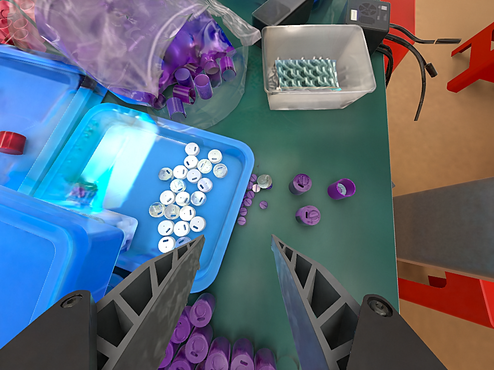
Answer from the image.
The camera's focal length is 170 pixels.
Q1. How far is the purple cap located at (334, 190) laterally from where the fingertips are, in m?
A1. 0.137 m right

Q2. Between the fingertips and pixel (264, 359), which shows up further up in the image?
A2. the fingertips

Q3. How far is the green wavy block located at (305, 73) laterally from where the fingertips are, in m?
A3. 0.113 m right

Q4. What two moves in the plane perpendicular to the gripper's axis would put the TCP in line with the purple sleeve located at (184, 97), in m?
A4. 0.105 m left / 0.144 m up

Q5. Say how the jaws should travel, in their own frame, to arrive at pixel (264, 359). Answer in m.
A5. 0.027 m right / 0.189 m down / 0.041 m forward

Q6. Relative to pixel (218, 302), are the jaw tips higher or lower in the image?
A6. higher

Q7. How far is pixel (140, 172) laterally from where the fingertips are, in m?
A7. 0.173 m left

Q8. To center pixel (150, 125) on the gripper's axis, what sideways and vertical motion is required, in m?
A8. 0.159 m left / 0.095 m up

